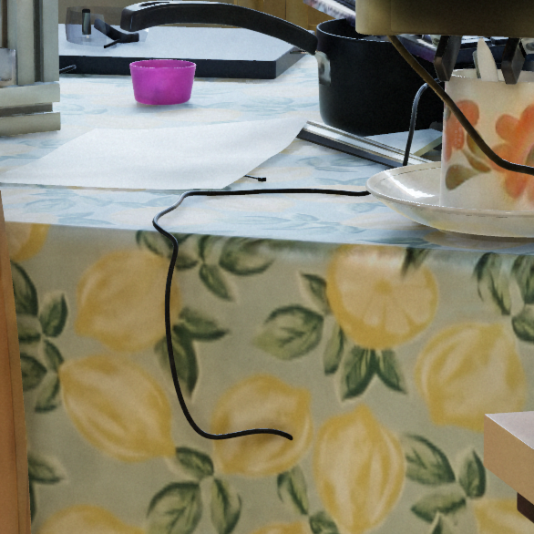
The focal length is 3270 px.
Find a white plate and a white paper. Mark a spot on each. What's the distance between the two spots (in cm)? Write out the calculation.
White plate: pixel (528, 226), depth ≈ 218.5 cm
White paper: pixel (188, 159), depth ≈ 253.1 cm
Offset in the image plane ≈ 26.1 cm
Depth offset = 253.1 - 218.5 = 34.6 cm
Straight-line distance = √(offset in the image plane² + depth offset²) = √(26.1² + 34.6²) = 43.3 cm
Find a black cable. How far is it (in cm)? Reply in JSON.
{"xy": [183, 405], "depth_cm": 222.1}
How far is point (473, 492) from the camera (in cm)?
221.6
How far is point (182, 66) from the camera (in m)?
2.861
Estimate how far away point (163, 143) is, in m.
2.607
